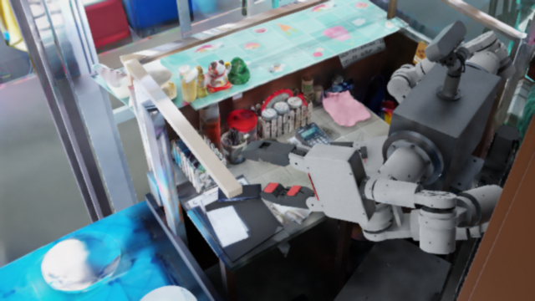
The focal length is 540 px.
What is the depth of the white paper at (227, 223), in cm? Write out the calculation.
True size ~ 9.8 cm
Opposite edges: (214, 230), (239, 218)
Size in pixels = sqrt((239 - 214)**2 + (230 - 218)**2) = 28 px
Depth = focal length * true size / size in pixels = 540 * 9.8 / 28 = 189.0 cm
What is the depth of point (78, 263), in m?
1.960
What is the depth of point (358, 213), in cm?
115.3
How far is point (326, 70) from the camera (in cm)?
235.7
